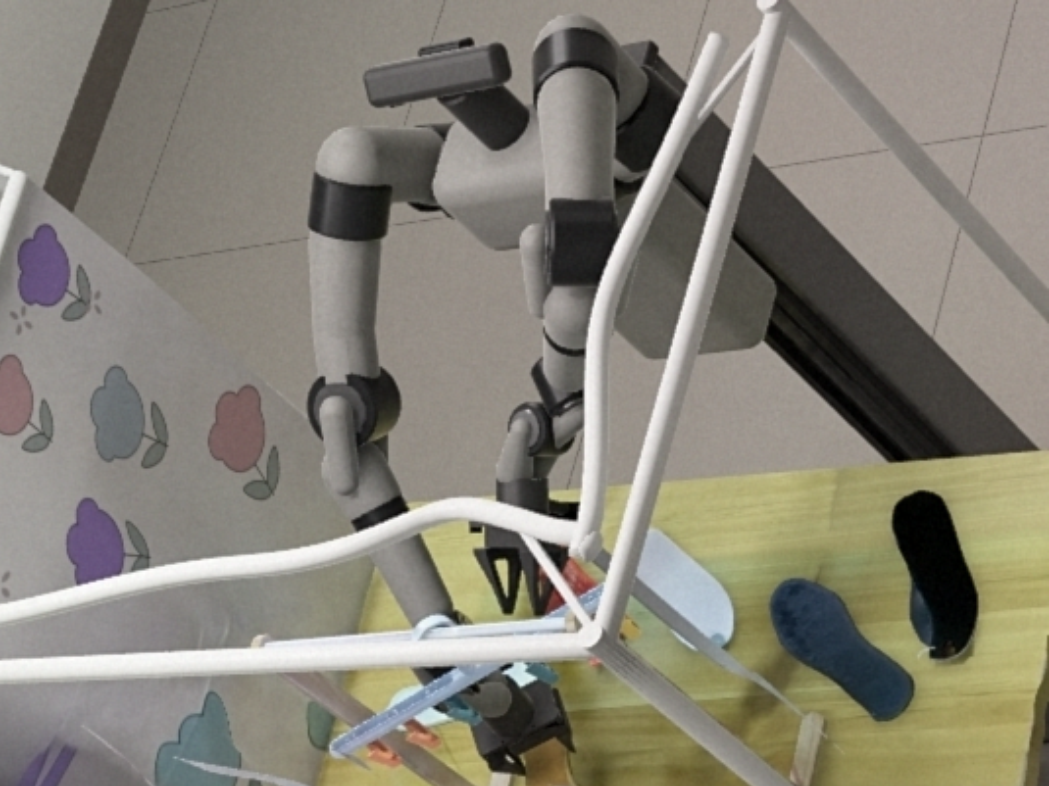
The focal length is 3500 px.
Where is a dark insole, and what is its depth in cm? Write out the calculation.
Pixel: (932, 587)
Endpoints: (910, 579), (968, 568)
Apparent size = sqrt((968 - 910)^2 + (579 - 568)^2) = 59 px
True size: about 6.8 cm
Distance = focal length * true size / apparent size = 3500 * 6.8 / 59 = 403.4 cm
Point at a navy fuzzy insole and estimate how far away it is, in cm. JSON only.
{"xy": [830, 649], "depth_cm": 389.0}
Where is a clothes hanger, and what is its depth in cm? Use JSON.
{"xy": [465, 675], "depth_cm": 371.0}
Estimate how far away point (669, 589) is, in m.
4.080
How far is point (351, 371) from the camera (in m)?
3.787
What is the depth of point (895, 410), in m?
4.177
